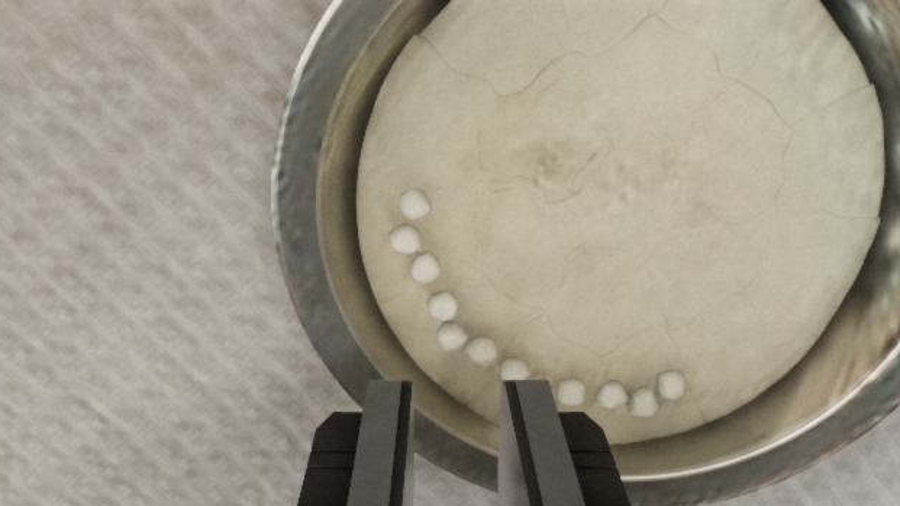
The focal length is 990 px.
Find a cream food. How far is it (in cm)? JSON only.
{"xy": [639, 205], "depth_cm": 19.9}
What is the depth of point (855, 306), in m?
0.210
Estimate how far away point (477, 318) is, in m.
0.209
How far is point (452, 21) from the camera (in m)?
0.187
